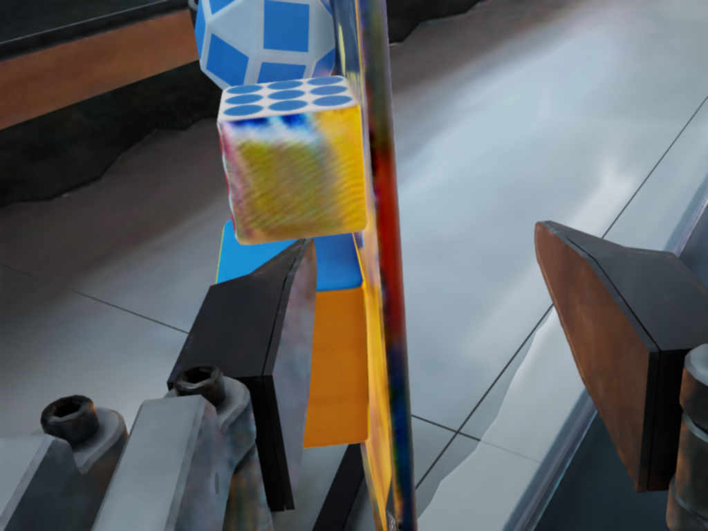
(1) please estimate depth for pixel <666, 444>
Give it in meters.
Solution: Roughly 0.09 meters
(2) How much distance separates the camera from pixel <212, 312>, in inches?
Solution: Roughly 4 inches
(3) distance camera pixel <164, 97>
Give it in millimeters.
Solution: Roughly 1415 millimeters
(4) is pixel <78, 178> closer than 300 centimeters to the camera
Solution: Yep
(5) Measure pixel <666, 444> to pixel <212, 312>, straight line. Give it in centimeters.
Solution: Roughly 6 centimeters
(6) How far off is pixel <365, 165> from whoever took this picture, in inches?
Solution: Roughly 7 inches
